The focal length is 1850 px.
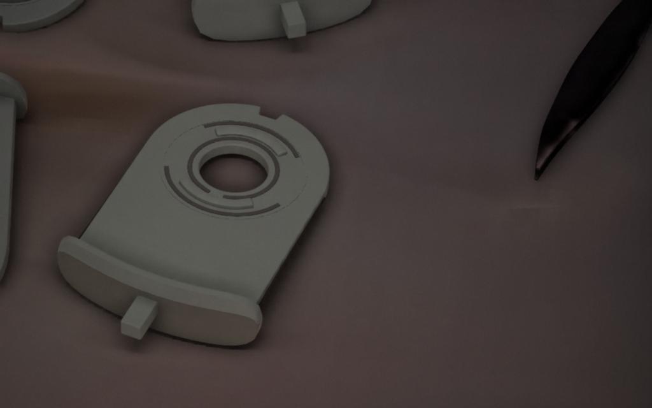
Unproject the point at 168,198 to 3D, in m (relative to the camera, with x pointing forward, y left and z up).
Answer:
(0.538, 0.046, 0.002)

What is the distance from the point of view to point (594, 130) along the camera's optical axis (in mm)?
571

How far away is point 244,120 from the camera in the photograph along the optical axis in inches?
22.18

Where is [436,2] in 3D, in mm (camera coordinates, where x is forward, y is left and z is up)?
(605, -36, 66)

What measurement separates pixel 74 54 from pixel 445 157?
12.3 centimetres

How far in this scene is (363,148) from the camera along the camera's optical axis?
22.23 inches

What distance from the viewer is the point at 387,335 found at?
521 millimetres

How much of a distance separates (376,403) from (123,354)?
7.2 cm

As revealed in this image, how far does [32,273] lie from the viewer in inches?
20.94

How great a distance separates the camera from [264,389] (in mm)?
509

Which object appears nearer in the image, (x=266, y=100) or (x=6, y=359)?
(x=6, y=359)

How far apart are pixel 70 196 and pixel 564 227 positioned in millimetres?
147

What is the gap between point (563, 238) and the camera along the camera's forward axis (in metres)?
0.544

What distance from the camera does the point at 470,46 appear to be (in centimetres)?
59.3

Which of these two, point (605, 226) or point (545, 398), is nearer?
point (545, 398)

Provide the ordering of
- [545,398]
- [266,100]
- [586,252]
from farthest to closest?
[266,100]
[586,252]
[545,398]

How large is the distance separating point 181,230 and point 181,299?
0.031 metres
